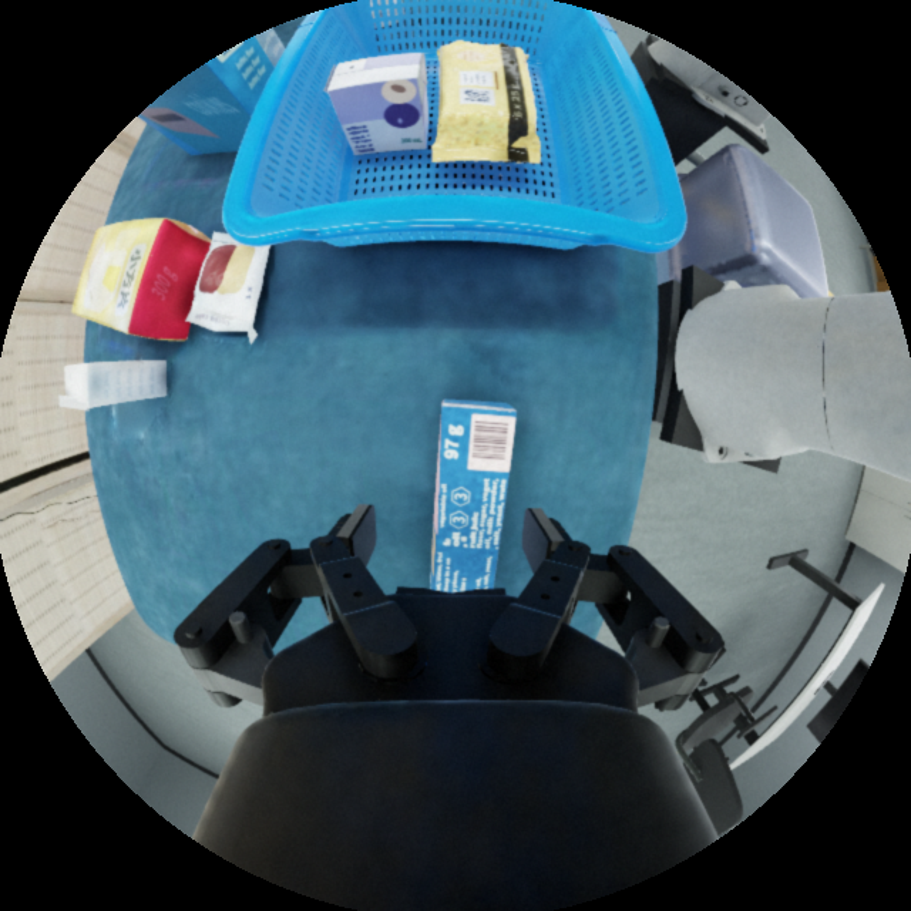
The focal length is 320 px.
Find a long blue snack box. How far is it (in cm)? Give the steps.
Position in the image: (491, 436)
Edges: (435, 494), (505, 499)
Apparent size = sqrt((505 - 435)^2 + (499 - 494)^2) = 70 px
Physical size ≈ 4.7 cm
Depth = focal length * physical size / apparent size = 320 * 4.7 / 70 = 21.5 cm
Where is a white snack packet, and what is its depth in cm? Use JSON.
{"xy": [237, 303], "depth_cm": 19.9}
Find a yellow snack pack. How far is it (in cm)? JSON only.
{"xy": [481, 123], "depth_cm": 13.9}
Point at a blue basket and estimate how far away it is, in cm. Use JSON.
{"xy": [658, 222], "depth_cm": 11.6}
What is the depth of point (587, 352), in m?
0.236
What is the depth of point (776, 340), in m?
0.124
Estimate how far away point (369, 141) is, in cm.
16.8
